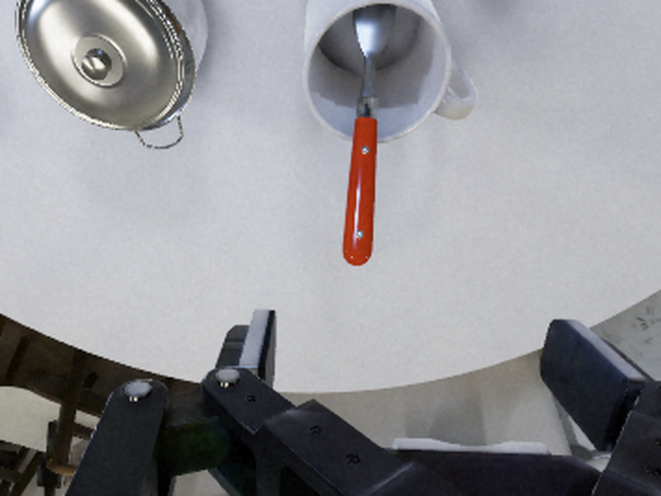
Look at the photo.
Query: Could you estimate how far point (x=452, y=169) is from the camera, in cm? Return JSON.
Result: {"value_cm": 44.1}
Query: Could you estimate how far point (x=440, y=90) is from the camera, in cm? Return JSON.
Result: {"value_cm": 29.0}
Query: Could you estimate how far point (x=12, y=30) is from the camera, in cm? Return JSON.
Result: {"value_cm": 35.5}
